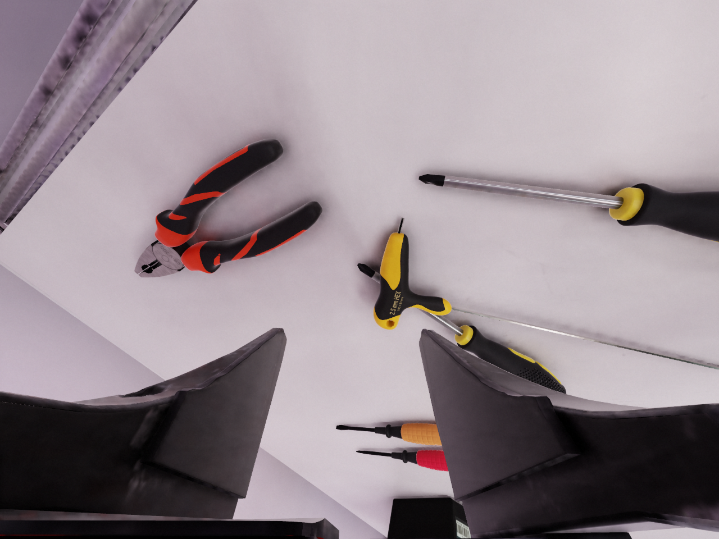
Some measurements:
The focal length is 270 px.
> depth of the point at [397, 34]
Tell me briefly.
125 mm from the camera.
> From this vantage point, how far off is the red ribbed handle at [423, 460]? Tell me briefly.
It's roughly 372 mm from the lens.
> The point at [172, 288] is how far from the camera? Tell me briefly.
The camera is 282 mm from the point at [172, 288].
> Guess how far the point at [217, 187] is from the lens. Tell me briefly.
It's 172 mm away.
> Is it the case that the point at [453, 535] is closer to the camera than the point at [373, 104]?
nope
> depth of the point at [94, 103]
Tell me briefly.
Maybe 197 mm.
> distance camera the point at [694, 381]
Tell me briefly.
The point at [694, 381] sits about 211 mm away.
